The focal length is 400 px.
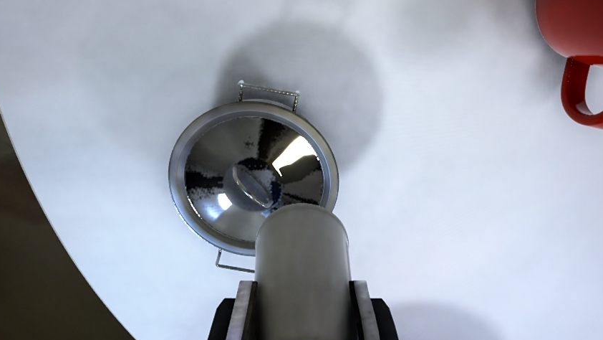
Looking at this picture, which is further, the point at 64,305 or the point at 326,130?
the point at 64,305

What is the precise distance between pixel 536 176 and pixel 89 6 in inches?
12.08

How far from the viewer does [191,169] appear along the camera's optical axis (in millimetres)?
233

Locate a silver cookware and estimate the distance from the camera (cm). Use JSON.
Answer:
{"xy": [231, 148], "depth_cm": 22.6}

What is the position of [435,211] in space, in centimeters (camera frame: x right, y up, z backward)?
(9.8, -3.1, -28.8)

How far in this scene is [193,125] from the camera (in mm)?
220

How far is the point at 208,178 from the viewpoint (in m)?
0.234

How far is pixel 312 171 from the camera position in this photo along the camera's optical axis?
234 millimetres

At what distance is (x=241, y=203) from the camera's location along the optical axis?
239mm

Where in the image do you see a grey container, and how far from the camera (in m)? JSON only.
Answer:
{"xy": [303, 234], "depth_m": 0.160}

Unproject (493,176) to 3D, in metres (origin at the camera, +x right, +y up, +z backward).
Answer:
(0.134, -0.004, -0.277)

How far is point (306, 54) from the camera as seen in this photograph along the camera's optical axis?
24.2cm

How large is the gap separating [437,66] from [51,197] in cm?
27.7

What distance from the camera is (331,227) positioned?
6.74 inches

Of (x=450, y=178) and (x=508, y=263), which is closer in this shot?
(x=450, y=178)

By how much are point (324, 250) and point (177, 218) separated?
0.168 meters

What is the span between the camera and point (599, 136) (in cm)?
26.5

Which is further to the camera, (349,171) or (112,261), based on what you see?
(112,261)

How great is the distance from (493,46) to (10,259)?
142.5 cm
